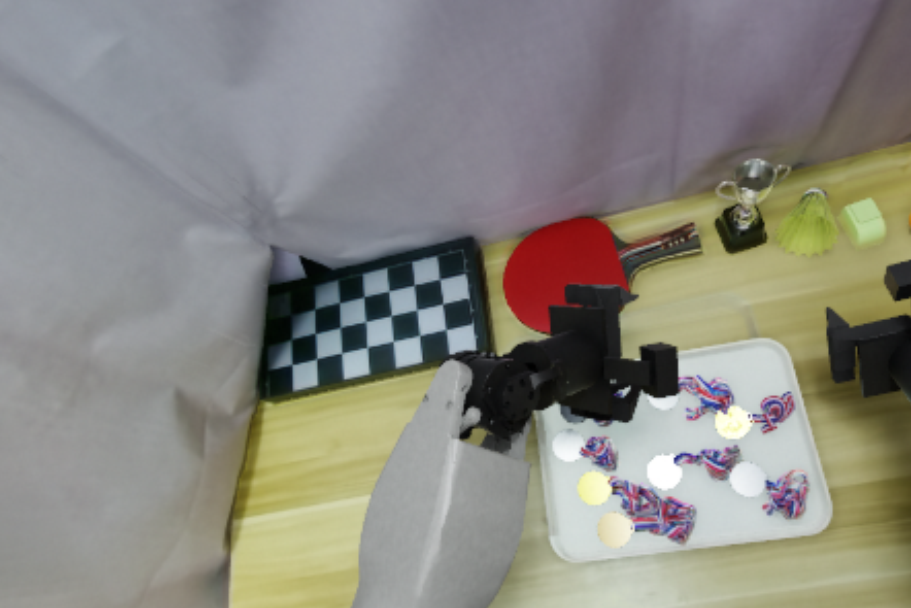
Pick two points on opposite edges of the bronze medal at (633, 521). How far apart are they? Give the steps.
Physical size: about 11.2 cm
Edges: (597, 523), (696, 520)
Size in the image = sqrt((696 - 597)^2 + (523 - 520)^2) = 99 px
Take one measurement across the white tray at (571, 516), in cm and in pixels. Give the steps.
Physical size: about 32.0 cm
Edges: (540, 467), (812, 433)
Size in the image = sqrt((812 - 540)^2 + (467 - 433)^2) = 274 px
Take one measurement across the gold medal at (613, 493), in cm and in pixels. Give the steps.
Physical size: about 9.8 cm
Edges: (577, 484), (659, 505)
Size in the image = sqrt((659 - 577)^2 + (505 - 484)^2) = 85 px
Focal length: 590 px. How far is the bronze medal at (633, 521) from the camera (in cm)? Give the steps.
Distance = focal length * physical size / size in the image = 590 * 11.2 / 99 = 66.7 cm
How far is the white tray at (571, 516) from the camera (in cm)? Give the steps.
Distance = focal length * physical size / size in the image = 590 * 32.0 / 274 = 68.9 cm
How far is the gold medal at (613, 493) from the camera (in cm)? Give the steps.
Distance = focal length * physical size / size in the image = 590 * 9.8 / 85 = 68.0 cm
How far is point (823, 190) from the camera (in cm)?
76.4
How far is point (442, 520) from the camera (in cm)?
40.6
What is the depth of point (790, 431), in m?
0.691
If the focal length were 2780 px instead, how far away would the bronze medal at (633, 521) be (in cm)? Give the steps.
Distance = focal length * physical size / size in the image = 2780 * 11.2 / 99 = 314.5 cm
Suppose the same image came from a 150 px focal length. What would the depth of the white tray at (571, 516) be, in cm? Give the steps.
Distance = focal length * physical size / size in the image = 150 * 32.0 / 274 = 17.5 cm
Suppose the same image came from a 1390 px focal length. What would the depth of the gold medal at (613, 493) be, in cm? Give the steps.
Distance = focal length * physical size / size in the image = 1390 * 9.8 / 85 = 160.3 cm
